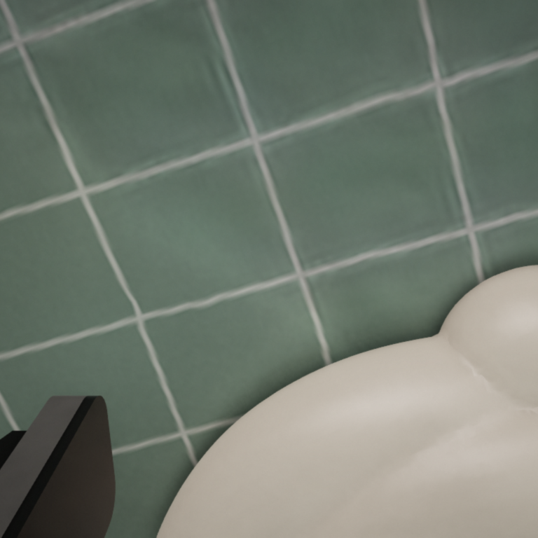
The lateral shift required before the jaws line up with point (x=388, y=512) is 0.012 meters right.
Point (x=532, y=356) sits 0.072 meters from the gripper's fingertips.
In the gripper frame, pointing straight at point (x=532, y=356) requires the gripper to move down.
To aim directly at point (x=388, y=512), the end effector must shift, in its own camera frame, down.
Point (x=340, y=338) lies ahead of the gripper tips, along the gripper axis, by 0.078 meters.
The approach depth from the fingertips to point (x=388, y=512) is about 0.038 meters.
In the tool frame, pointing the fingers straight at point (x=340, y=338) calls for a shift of 0.003 meters right and 0.021 meters down.
